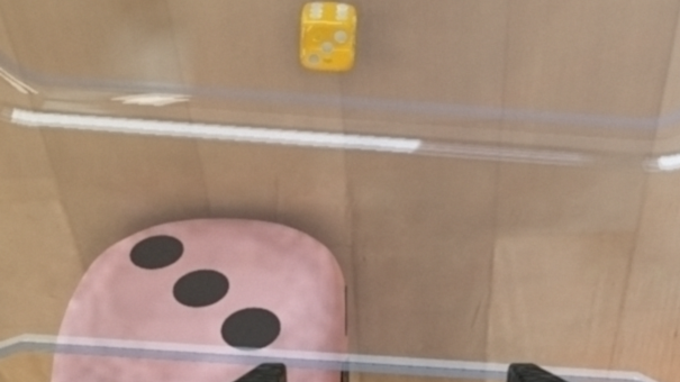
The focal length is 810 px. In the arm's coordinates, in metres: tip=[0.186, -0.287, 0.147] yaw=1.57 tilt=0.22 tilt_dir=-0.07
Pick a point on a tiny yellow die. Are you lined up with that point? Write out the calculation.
Tiny yellow die: pixel (325, 37)
Going straight down, the gripper lands at: (387, 60)
Error right in the image ≈ -0.017 m
Error up in the image ≈ 0.013 m
Image right, in the arm's axes = (cos(yaw), sin(yaw)) = (cos(1.57), sin(1.57)) = (0.001, 1.000)
Image up, in the arm's axes = (-sin(yaw), cos(yaw)) = (-1.000, 0.001)
Move = error right · image right + error up · image up = -0.017 · (0.001, 1.000) + 0.013 · (-1.000, 0.001) = (-0.013, -0.017) m
Target = tip + move = (0.186, -0.287) + (-0.013, -0.017) = (0.173, -0.304) m
Length of the move = √((-0.013)² + (-0.017)²) = 0.021 m
Lined up (within 0.02 m)? 0.021 ≥ 0.02, so no
